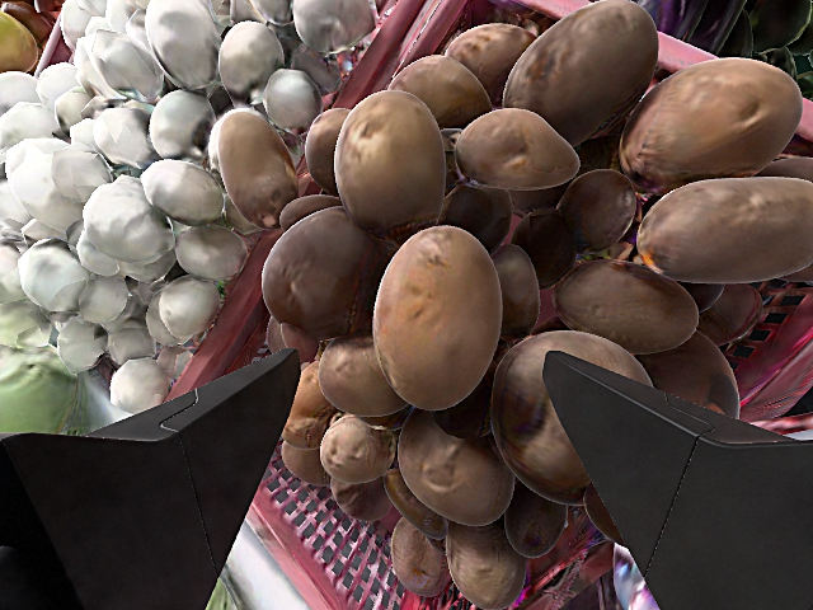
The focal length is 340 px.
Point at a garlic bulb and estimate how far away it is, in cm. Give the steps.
Position in the image: (123, 237)
Edges: (96, 248), (151, 204)
Apparent size = √((151 − 96)² + (248 − 204)²) = 70 px
True size ≈ 4.7 cm
Depth = focal length × true size / apparent size = 340 × 4.7 / 70 = 22.8 cm
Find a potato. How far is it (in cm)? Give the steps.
Position in the image: (455, 351)
Edges: (438, 226), (438, 410)
Apparent size = 410 − 226 = 184 px
True size ≈ 8.6 cm
Depth = focal length × true size / apparent size = 340 × 8.6 / 184 = 15.9 cm
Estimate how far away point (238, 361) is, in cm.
30.9
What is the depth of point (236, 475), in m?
0.074
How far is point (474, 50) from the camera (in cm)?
21.3
